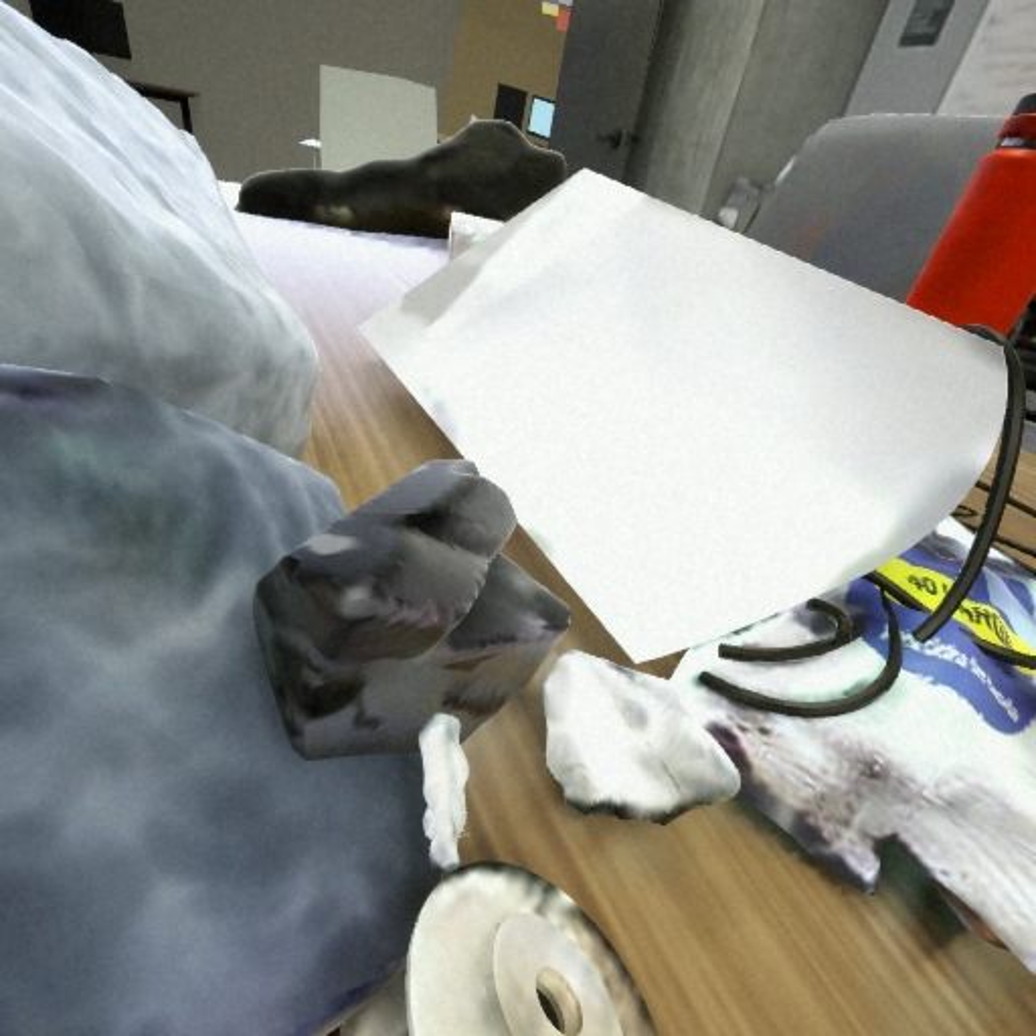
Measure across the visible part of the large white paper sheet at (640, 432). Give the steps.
Actual size ≈ 17.7 cm
Endpoints: (524, 529), (831, 274)
Size in the image = √((831 − 524)² + (529 − 274)²) = 399 px
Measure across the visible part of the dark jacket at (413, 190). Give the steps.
Actual size ≈ 44.5 cm
Endpoints: (291, 220), (562, 155)
Size in the image = √((562 − 291)² + (220 − 155)²) = 279 px
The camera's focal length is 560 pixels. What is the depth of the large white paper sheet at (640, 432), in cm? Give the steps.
Distance from the camera = focal length × actual size / size in the image = 560 × 17.7 / 399 = 24.8 cm
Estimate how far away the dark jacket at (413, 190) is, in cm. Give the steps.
Distance from the camera = focal length × actual size / size in the image = 560 × 44.5 / 279 = 89.3 cm
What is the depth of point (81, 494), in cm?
9.6
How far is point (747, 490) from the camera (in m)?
0.227
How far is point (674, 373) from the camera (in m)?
0.268
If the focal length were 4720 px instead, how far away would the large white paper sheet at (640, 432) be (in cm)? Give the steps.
Distance from the camera = focal length × actual size / size in the image = 4720 × 17.7 / 399 = 209.4 cm
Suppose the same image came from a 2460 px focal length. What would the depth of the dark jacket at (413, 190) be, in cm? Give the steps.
Distance from the camera = focal length × actual size / size in the image = 2460 × 44.5 / 279 = 392.4 cm
